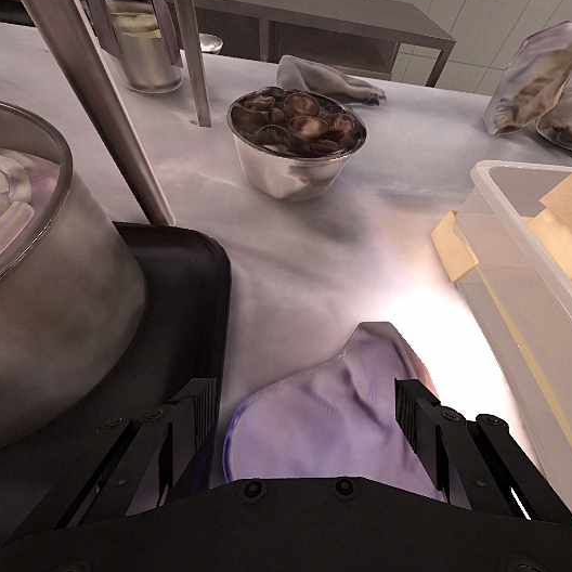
Relative to the camera, point [499, 125] sits at a depth of 44 cm.
The white strips near [10, 218] has a depth from the camera of 13 cm.
Measured in 3D, the distance from the plastic bag near [531, 87] to point [137, 411] is 82 cm.
The white strips near [10, 218] and point [289, 154] sit about 21 cm from each other.
In camera coordinates, the plastic bag near [531, 87] has a depth of 39 cm.
In this photo, of point [119, 2] and point [289, 154], the one closer to the camera is point [289, 154].
